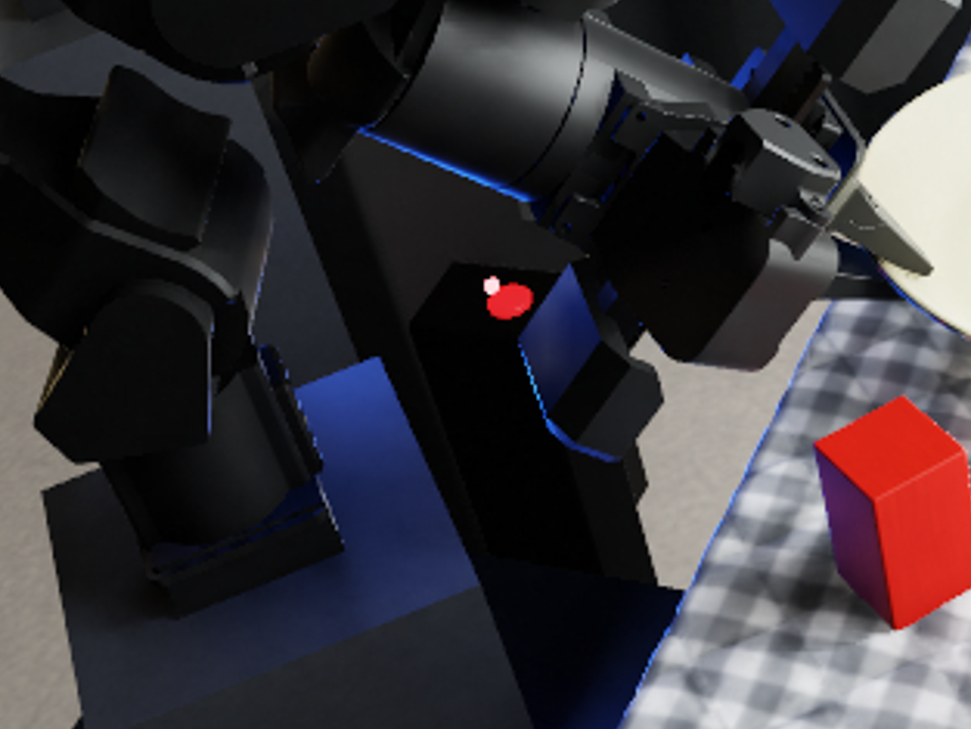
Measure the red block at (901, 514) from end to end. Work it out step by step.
Real span ≈ 6.5 cm
Edges: (881, 406), (921, 616)
Apparent span = √((921 - 881)² + (616 - 406)²) = 214 px
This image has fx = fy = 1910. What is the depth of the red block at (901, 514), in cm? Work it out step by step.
Distance = focal length · real span / apparent span = 1910 · 6.5 / 214 = 58.0 cm
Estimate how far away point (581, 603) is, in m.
1.34
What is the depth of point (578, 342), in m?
0.61
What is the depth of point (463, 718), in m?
0.67
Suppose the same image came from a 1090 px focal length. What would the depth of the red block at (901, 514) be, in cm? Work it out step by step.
Distance = focal length · real span / apparent span = 1090 · 6.5 / 214 = 33.1 cm
